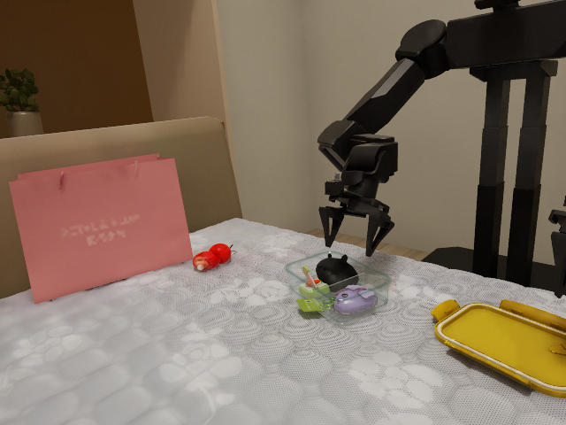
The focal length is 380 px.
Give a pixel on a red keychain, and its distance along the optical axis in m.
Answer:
(204, 259), 0.899 m

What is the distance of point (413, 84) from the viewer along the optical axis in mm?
1019

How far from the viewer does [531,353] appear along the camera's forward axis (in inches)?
21.03

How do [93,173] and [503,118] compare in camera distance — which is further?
[503,118]

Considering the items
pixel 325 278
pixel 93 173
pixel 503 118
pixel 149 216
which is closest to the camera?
pixel 325 278

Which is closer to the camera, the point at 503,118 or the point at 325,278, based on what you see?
the point at 325,278

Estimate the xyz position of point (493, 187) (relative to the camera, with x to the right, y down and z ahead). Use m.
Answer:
(0.609, -0.073, 1.109)

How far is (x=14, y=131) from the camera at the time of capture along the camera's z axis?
1.160 m

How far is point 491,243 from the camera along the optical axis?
1.156m

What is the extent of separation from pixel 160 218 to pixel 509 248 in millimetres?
981

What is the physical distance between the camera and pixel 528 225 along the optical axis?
1073mm

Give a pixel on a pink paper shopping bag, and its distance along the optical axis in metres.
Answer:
(69,227), 0.815 metres

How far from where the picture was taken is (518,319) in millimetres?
606

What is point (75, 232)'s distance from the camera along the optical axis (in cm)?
82.3

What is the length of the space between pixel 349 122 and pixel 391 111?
0.584 feet

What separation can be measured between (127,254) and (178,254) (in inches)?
4.65

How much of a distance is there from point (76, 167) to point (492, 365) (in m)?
0.907

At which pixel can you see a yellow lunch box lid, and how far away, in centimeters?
[525,343], 55.5 centimeters

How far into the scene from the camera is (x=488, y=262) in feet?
3.858

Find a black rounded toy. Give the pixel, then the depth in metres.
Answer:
(340,272), 0.737 metres

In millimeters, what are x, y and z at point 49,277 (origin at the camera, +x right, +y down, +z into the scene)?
(-494, 138, 814)
